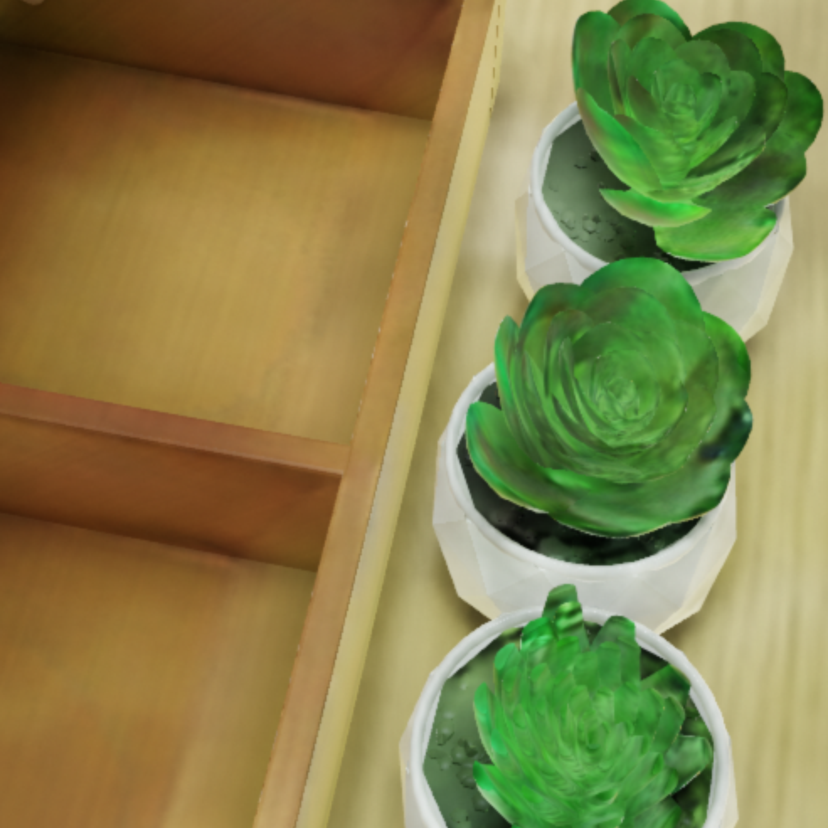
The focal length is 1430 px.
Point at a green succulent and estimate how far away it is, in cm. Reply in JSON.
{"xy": [598, 428], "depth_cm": 26.4}
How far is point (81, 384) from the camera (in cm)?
32.7
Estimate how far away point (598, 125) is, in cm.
28.0
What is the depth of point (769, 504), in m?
0.328
